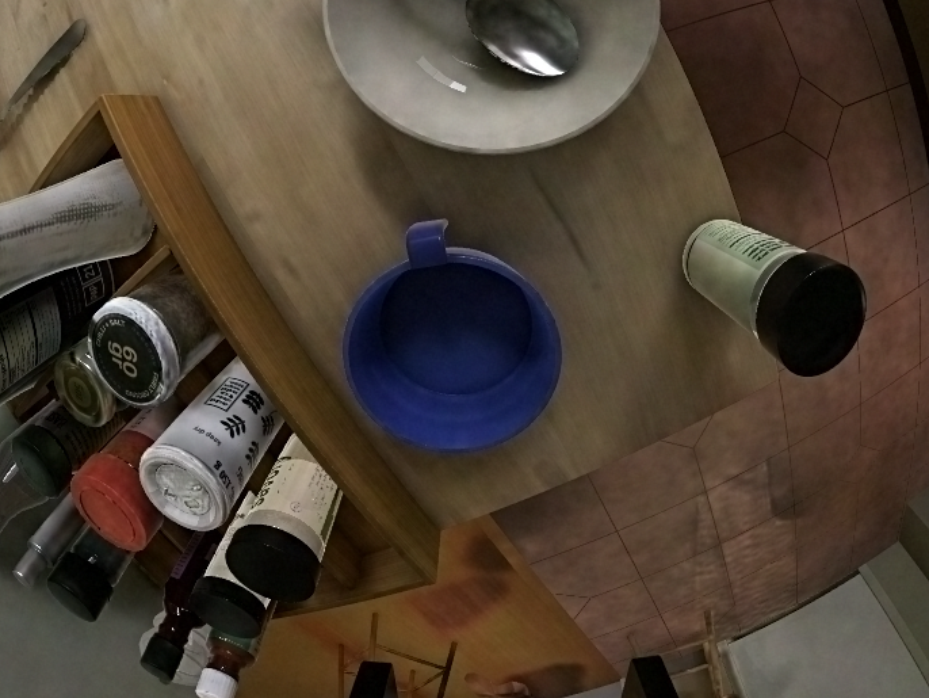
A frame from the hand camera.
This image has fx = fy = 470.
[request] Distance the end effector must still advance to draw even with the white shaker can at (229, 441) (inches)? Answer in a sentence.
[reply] Along the tool axis, the white shaker can at (229, 441) sits beyond the tool tip by 4.1 inches.
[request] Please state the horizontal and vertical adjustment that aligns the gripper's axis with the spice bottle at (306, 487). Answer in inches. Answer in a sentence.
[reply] Aligning the claw with the spice bottle at (306, 487) in the tool frame takes 4.1 inches left and 0.7 inches down.
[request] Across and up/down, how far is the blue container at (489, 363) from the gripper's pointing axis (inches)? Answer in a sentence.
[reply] To center the blue container at (489, 363) on the tool axis, the gripper moves 0.2 inches left and 1.7 inches up.
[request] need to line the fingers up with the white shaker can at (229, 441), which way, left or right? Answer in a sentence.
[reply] Relative to my fingers, the white shaker can at (229, 441) is on my left.
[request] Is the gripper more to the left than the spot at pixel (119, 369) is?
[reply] No
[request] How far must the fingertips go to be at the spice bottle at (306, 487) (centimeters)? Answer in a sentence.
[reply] The gap from the gripper tips to the spice bottle at (306, 487) is around 17.8 centimeters.
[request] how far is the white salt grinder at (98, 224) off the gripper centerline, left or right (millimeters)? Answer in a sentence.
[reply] The left-right offset of the white salt grinder at (98, 224) with respect to the end effector is 211 millimeters left.
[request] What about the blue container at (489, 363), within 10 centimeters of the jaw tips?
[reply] No
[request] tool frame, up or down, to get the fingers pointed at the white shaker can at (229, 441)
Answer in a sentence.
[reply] To aim directly at the white shaker can at (229, 441), the end effector must shift, in its own frame, up.
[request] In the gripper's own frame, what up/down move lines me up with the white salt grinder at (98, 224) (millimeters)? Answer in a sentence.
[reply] The gripper's vertical error to the white salt grinder at (98, 224), expressed in its own frame, is 131 millimeters up.
